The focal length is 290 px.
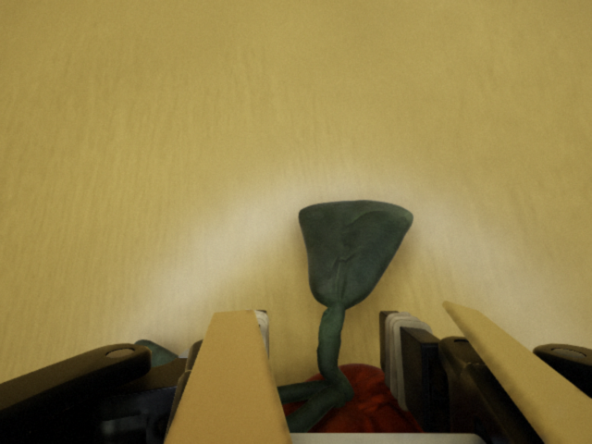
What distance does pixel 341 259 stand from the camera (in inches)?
5.01

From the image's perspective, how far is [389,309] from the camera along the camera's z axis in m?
0.167

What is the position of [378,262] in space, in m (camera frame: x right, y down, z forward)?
(0.037, 0.018, 0.126)

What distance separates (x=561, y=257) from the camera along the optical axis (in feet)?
0.567

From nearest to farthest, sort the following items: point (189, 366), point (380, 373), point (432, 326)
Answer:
point (189, 366) → point (380, 373) → point (432, 326)

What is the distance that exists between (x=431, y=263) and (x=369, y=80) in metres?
0.147

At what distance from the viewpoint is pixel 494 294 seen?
16.7 cm

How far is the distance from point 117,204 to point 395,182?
0.627 feet

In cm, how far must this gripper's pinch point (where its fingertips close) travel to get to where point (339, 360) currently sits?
5.9

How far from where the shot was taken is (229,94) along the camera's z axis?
0.736 ft

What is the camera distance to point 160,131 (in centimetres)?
21.5

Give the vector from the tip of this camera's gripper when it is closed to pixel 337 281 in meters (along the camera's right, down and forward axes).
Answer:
(0.006, -0.020, 0.007)

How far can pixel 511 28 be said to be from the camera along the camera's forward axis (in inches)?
9.31

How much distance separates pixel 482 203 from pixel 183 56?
0.841 feet

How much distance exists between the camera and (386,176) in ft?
0.641

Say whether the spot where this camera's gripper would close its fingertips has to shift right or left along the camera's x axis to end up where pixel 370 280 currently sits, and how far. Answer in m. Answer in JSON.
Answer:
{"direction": "right", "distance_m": 0.020}

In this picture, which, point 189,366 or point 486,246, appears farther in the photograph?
point 486,246

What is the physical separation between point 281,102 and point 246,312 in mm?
192

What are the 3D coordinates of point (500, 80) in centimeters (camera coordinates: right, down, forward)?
(15.7, -10.9, 21.9)

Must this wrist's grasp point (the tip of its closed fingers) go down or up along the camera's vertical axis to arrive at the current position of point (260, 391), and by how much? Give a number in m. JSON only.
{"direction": "up", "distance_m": 0.027}

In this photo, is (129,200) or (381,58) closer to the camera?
(129,200)

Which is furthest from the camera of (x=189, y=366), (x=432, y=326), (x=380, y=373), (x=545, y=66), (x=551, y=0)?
(x=551, y=0)

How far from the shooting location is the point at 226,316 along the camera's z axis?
0.062 meters

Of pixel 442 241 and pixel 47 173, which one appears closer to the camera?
pixel 442 241

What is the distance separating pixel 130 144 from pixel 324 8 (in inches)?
7.95

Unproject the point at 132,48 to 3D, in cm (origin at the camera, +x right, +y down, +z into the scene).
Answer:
(-14.0, -14.9, 24.5)

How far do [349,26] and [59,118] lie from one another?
0.810 ft
